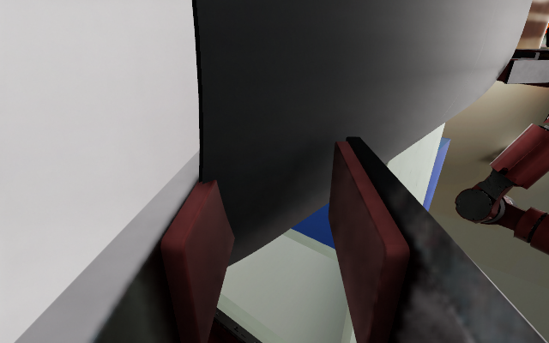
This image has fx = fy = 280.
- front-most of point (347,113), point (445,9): Point (347,113)
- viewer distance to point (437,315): 28 mm
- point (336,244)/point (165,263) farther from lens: Point (336,244)
